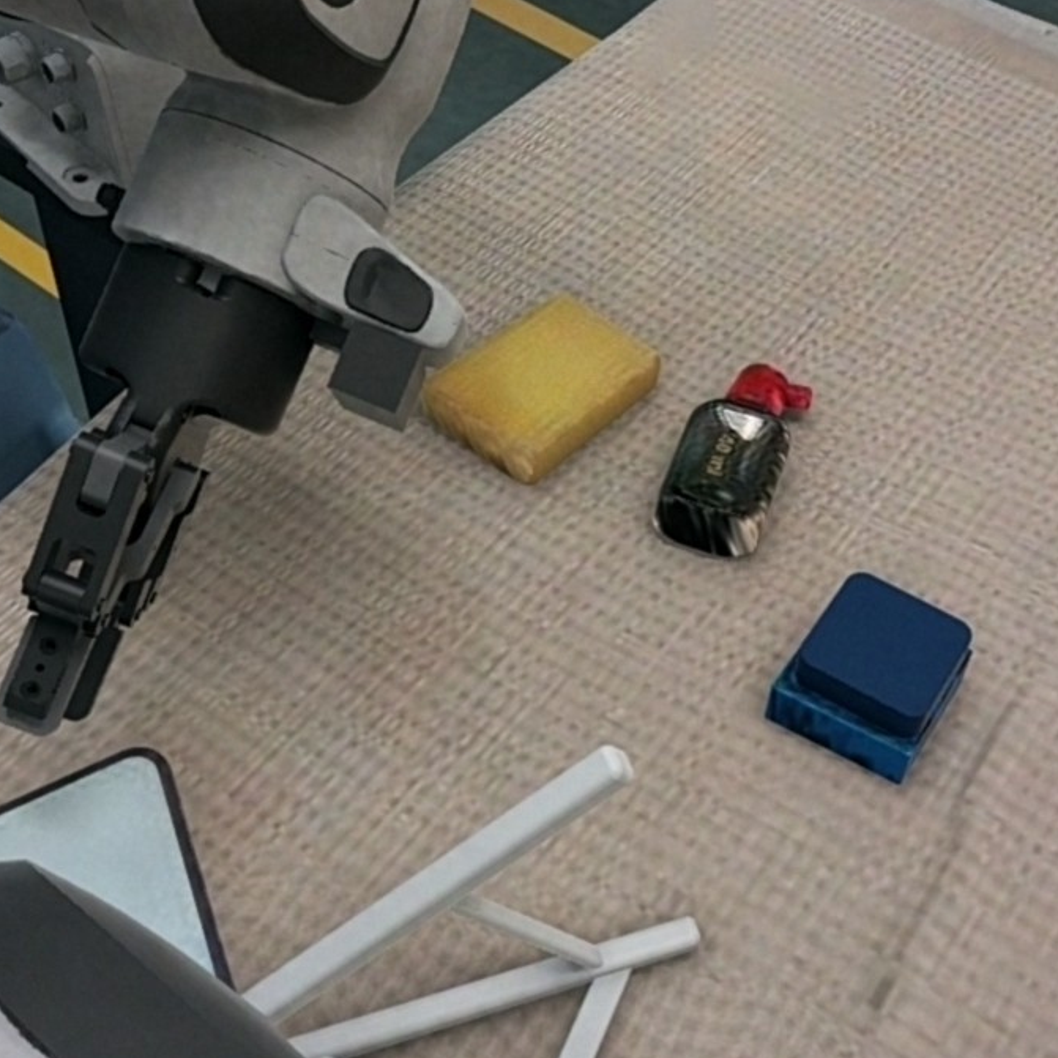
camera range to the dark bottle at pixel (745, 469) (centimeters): 76.7
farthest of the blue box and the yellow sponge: yellow sponge
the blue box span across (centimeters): 6.7
